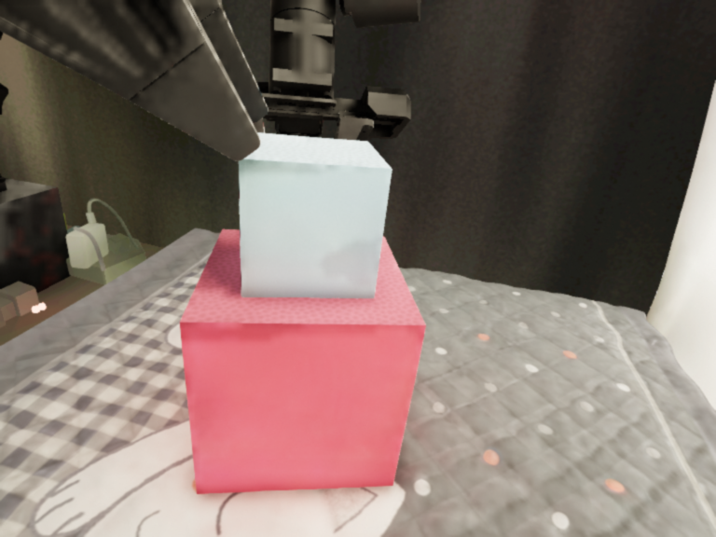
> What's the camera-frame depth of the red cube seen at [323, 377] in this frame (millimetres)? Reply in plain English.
The estimated depth of the red cube seen at [323, 377] from the camera is 187mm.
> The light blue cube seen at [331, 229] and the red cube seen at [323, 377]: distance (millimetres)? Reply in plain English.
The vector from the light blue cube seen at [331, 229] to the red cube seen at [323, 377] has a length of 64mm.
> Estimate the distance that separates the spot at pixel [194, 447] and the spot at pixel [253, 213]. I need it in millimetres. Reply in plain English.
The distance of the spot at pixel [194, 447] from the spot at pixel [253, 213] is about 111mm.
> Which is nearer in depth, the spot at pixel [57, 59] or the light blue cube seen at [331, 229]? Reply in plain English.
Of the spot at pixel [57, 59] and the light blue cube seen at [331, 229], nearest the camera position is the spot at pixel [57, 59].
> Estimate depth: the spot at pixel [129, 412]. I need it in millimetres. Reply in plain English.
Along the camera's viewing axis, the spot at pixel [129, 412] is 252mm out.
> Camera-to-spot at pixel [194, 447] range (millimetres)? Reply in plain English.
The spot at pixel [194, 447] appears at a camera distance of 196mm.
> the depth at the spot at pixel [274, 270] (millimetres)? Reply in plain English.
In camera coordinates, the spot at pixel [274, 270] has a depth of 184mm.
